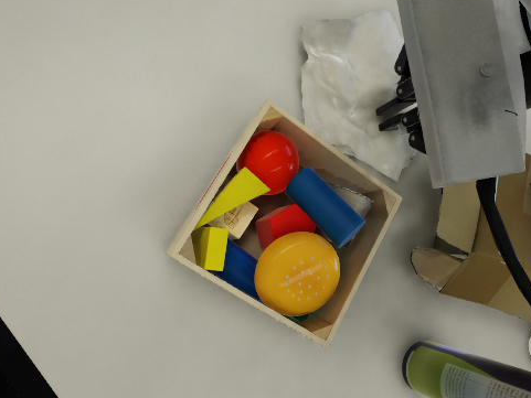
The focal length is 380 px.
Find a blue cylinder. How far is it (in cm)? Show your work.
Location: (315, 201)
Edge pixels: (293, 176), (353, 235)
Apparent size = sqrt((353 - 293)^2 + (235 - 176)^2) = 84 px
True size: about 6.3 cm
Distance from the camera = focal length * true size / apparent size = 380 * 6.3 / 84 = 28.5 cm
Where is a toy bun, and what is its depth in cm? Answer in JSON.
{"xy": [305, 264], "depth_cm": 27.2}
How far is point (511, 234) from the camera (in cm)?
34.5
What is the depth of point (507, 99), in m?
0.173
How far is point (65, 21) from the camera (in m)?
0.292
